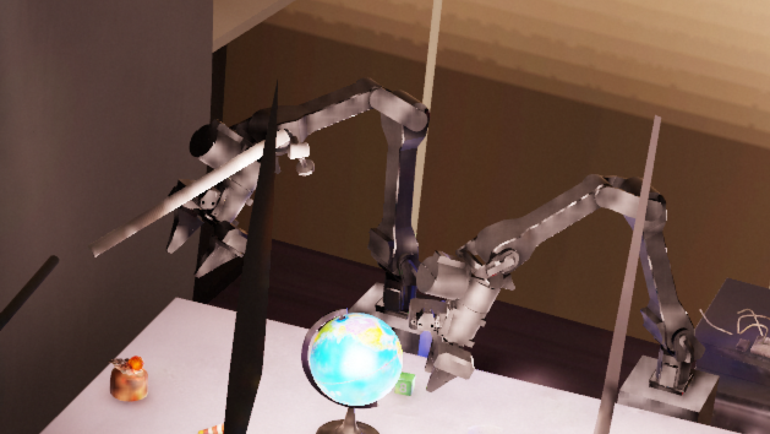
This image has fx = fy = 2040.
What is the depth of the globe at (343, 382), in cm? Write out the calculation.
Actual size ≈ 13.5 cm
Edge pixels: (303, 371), (385, 394)
Size in the image = √((385 - 303)² + (394 - 371)²) = 85 px
Distance = focal length × actual size / size in the image = 2040 × 13.5 / 85 = 324.0 cm
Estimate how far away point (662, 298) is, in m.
3.35
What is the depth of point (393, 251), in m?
3.46
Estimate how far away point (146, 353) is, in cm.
329.8
